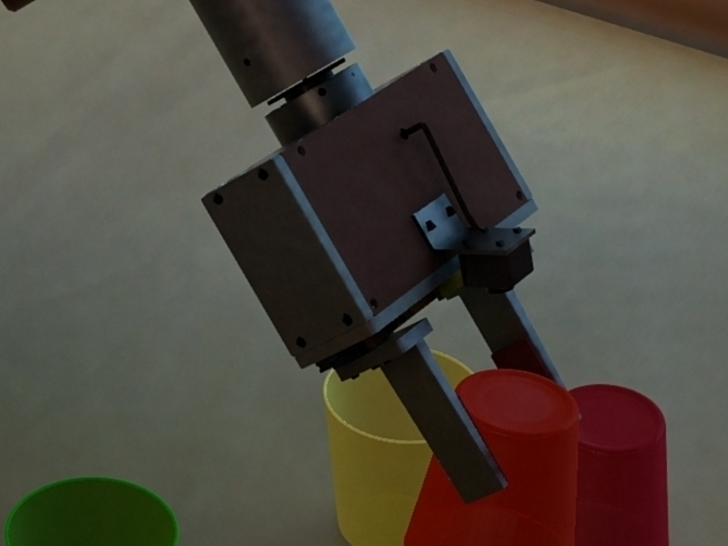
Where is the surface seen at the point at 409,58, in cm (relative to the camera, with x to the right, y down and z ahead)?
(2.8, -13.2, 178.7)

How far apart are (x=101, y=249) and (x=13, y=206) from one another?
0.066 metres

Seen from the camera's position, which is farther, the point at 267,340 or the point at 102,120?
the point at 102,120

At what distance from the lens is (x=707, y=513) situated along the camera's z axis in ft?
4.715

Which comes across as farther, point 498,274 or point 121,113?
point 121,113

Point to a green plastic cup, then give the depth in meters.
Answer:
(113,531), 1.317 meters

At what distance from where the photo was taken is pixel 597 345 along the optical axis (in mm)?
1549

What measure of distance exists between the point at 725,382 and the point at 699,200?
6.86 inches

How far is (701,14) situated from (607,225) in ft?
0.837

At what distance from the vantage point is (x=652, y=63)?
179.7cm

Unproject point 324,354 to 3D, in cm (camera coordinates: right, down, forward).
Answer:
(-1.6, 3.3, 119.0)

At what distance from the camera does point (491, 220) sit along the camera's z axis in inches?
49.72

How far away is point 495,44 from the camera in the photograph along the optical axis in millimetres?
1806

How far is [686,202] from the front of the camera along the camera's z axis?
1.669 metres

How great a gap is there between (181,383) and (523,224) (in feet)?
0.810

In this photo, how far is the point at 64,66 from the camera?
5.763ft

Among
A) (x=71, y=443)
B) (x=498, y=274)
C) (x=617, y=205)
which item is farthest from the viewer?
(x=617, y=205)

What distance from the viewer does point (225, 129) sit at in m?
1.707
